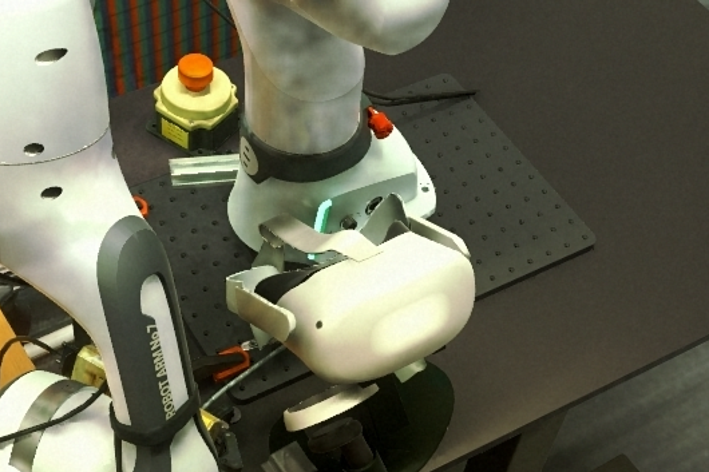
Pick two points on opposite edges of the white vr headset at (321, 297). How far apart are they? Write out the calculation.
True span: about 21.3 cm
Edge pixels: (235, 313), (473, 270)
Span in the image = sqrt((473 - 235)^2 + (313 - 270)^2) = 242 px
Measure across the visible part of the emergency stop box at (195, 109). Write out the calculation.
True span: about 10.3 cm
Edge pixels: (165, 142), (226, 76)
Span in the image = sqrt((226 - 165)^2 + (142 - 76)^2) = 90 px
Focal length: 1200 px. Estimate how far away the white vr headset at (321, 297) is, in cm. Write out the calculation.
Depth = focal length * true span / span in the image = 1200 * 21.3 / 242 = 105.6 cm
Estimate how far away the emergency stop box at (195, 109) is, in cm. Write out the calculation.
Depth = focal length * true span / span in the image = 1200 * 10.3 / 90 = 137.3 cm
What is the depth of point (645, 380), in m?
2.293
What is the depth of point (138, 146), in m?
1.371
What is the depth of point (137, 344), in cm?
75.3
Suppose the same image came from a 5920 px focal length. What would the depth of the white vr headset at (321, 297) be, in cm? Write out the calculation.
Depth = focal length * true span / span in the image = 5920 * 21.3 / 242 = 521.1 cm
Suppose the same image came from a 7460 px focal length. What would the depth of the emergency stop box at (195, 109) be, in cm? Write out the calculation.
Depth = focal length * true span / span in the image = 7460 * 10.3 / 90 = 853.8 cm
